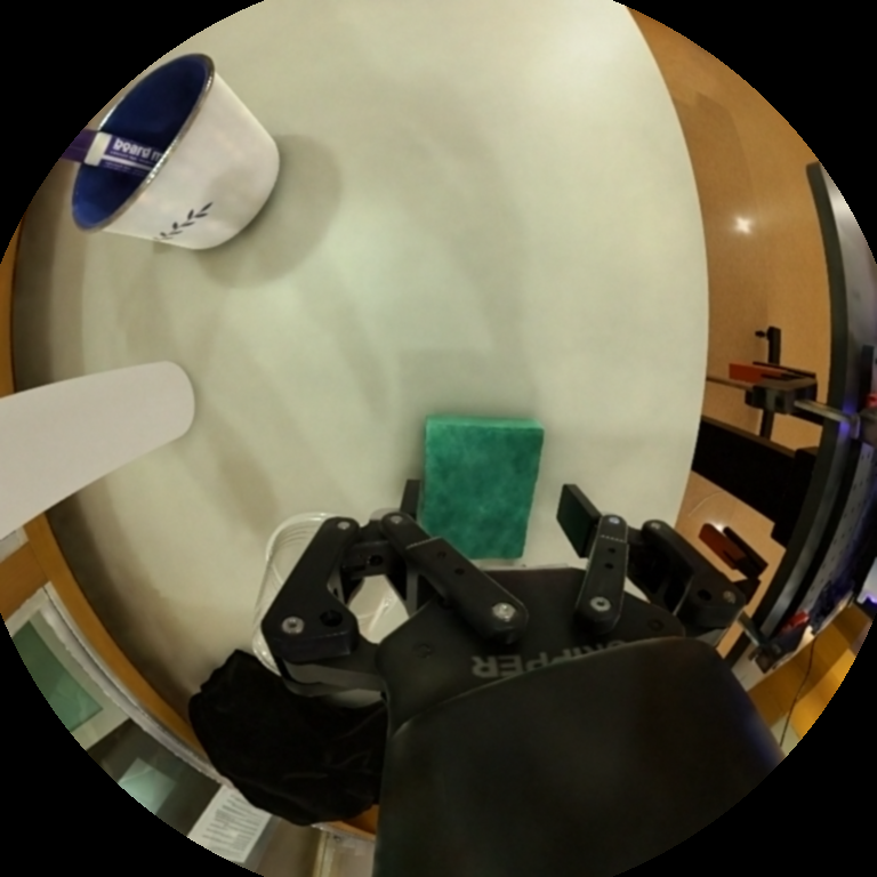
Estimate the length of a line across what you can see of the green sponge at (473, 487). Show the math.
True size ≈ 5.7 cm
Endpoints: (424, 485), (534, 490)
Size in pixels = sqrt((534 - 424)^2 + (490 - 485)^2) = 110 px
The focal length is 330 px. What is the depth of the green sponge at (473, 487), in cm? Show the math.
Depth = focal length * true size / size in pixels = 330 * 5.7 / 110 = 17.1 cm
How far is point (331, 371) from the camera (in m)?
0.17
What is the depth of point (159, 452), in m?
0.18
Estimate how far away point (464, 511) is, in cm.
16.7
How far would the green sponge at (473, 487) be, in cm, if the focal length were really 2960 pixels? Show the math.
Depth = focal length * true size / size in pixels = 2960 * 5.7 / 110 = 153.4 cm
